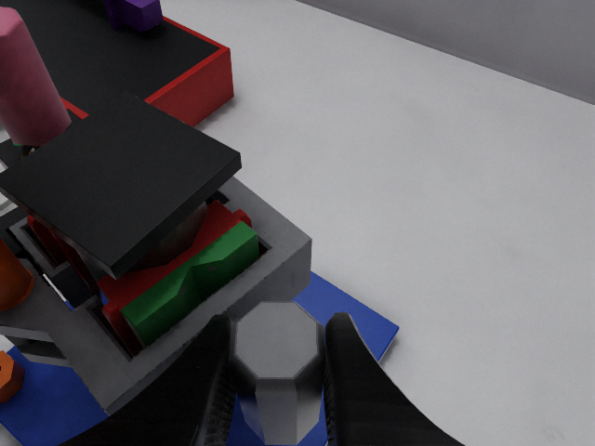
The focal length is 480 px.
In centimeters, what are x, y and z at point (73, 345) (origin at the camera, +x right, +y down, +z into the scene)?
(-6.1, 3.3, 12.9)

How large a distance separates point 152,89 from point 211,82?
46 mm

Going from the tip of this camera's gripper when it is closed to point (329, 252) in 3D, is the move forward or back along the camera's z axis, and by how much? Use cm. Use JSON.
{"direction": "forward", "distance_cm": 15.3}

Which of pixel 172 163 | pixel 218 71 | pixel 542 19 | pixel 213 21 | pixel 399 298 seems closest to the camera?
pixel 172 163

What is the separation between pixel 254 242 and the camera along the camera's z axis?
140 mm

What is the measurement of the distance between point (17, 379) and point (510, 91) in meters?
0.38

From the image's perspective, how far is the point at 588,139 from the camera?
1.150ft

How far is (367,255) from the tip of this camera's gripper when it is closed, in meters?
0.16

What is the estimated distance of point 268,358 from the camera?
4.10 inches

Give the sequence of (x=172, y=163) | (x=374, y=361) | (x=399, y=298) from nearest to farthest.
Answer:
1. (x=374, y=361)
2. (x=172, y=163)
3. (x=399, y=298)

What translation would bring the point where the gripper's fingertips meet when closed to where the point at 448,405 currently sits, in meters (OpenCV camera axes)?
(0.078, 0.056, 0.103)

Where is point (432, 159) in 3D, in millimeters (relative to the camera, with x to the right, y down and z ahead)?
(94, -44, 332)

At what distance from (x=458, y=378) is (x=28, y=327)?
19.6 cm

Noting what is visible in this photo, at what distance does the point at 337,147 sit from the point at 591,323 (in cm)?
18.8

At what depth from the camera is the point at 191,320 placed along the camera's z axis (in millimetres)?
134

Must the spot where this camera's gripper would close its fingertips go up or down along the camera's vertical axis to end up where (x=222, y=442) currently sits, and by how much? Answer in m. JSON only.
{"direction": "down", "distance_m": 0.018}

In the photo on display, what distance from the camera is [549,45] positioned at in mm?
364

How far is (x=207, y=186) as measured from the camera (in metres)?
0.12

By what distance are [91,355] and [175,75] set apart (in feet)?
0.74

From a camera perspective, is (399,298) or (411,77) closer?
(399,298)

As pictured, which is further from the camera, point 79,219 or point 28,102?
point 28,102

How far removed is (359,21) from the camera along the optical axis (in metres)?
0.44

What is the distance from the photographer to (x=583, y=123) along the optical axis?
0.36 m

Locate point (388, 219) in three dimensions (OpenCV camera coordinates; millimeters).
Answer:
(57, -2, 299)

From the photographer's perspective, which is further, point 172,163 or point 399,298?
point 399,298

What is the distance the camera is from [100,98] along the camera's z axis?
0.960 feet
